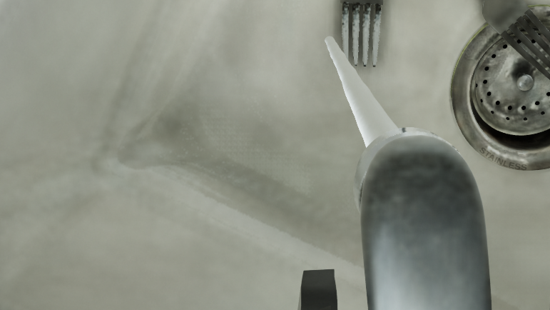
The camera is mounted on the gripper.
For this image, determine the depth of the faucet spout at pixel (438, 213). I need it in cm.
It's 13.8 cm away.
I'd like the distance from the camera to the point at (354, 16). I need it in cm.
That's 46.2 cm.
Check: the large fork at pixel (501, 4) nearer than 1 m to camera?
yes
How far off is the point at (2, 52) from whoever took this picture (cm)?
I'd estimate 30.4 cm.
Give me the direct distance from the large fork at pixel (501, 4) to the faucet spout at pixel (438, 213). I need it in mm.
364 mm
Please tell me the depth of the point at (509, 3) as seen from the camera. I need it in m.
Roughly 0.465 m from the viewpoint.
